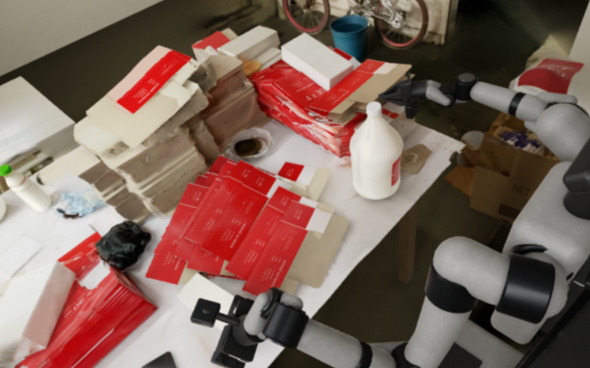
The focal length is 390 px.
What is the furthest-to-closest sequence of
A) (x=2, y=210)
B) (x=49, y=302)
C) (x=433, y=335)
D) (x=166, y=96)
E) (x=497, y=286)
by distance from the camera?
(x=2, y=210) → (x=166, y=96) → (x=49, y=302) → (x=433, y=335) → (x=497, y=286)

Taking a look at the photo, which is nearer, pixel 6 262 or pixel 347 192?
pixel 347 192

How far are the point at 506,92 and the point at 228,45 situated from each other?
1.087 metres

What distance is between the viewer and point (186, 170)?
1.291 metres

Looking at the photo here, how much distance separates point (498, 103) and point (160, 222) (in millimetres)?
1086

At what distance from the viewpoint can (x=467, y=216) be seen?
2117mm

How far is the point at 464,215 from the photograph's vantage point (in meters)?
2.124

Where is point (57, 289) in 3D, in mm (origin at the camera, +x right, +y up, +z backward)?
(-643, -293, -1137)

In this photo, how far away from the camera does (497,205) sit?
6.529ft

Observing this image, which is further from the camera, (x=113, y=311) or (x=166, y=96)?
(x=166, y=96)

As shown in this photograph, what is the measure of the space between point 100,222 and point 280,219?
2.075 feet

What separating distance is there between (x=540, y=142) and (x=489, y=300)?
1.549m

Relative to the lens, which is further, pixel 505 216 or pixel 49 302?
pixel 505 216

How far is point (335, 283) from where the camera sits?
104.0 cm

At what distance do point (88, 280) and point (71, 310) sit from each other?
11.1 centimetres

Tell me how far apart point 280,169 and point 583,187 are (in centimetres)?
99.2

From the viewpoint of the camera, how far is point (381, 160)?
3.430 feet

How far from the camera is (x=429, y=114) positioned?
2.741 metres

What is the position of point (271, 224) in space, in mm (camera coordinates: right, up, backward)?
(-65, -122, -1175)

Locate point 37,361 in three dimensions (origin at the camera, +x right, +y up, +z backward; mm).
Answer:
(-611, -428, -991)

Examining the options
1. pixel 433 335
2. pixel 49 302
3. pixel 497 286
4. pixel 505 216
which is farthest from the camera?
pixel 505 216

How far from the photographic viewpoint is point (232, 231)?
1158 mm

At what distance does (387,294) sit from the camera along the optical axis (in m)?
1.914
